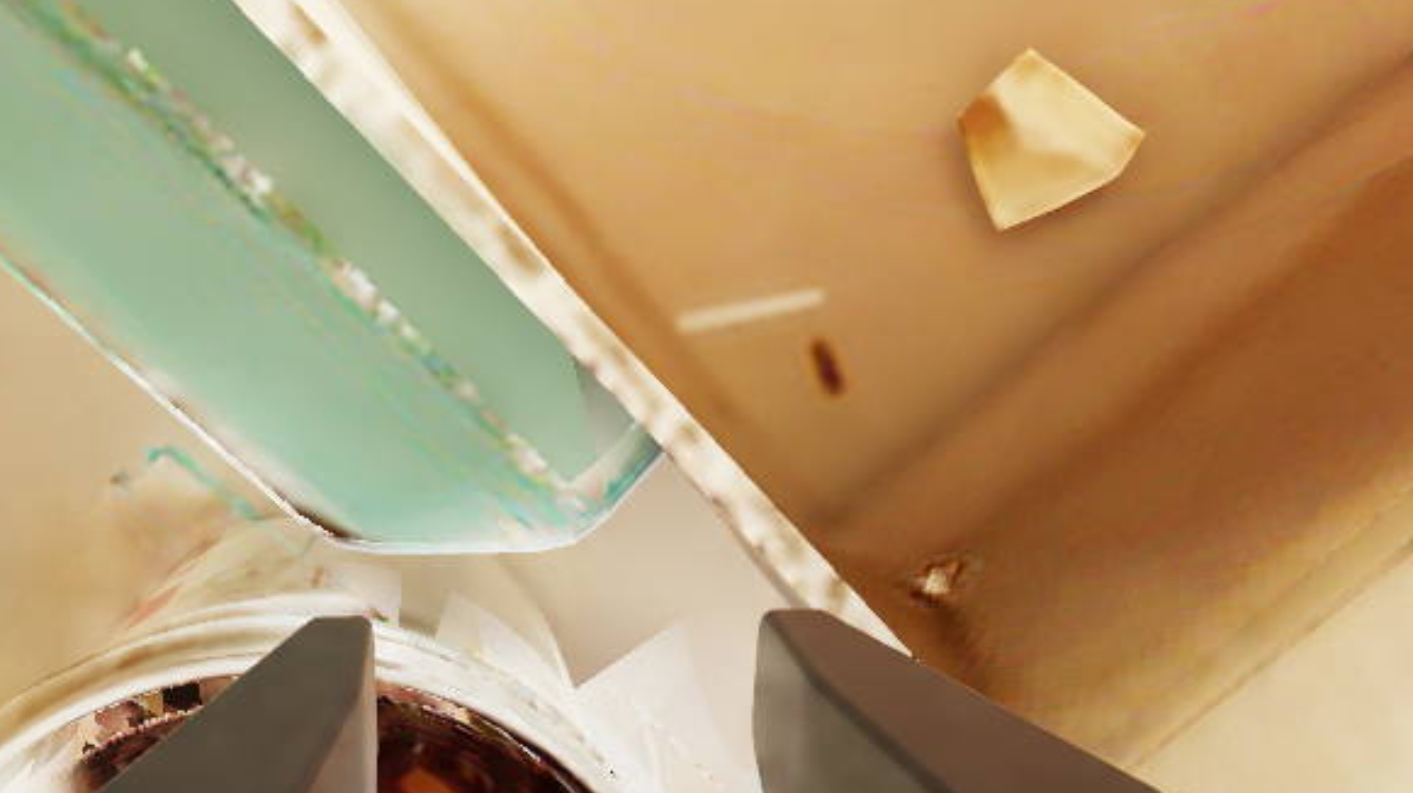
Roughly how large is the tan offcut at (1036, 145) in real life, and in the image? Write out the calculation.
Actual size ≈ 1.7 cm
Opposite edges: (982, 200), (1090, 92)
Size in the image = √((1090 - 982)² + (200 - 92)²) = 153 px
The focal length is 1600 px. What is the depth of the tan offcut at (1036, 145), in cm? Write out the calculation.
Distance from the camera = focal length × actual size / size in the image = 1600 × 1.7 / 153 = 17.8 cm
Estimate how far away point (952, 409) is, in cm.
20.3
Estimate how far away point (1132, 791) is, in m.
0.08
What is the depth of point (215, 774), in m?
0.08
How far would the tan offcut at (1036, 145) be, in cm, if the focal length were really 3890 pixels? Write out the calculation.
Distance from the camera = focal length × actual size / size in the image = 3890 × 1.7 / 153 = 43.2 cm
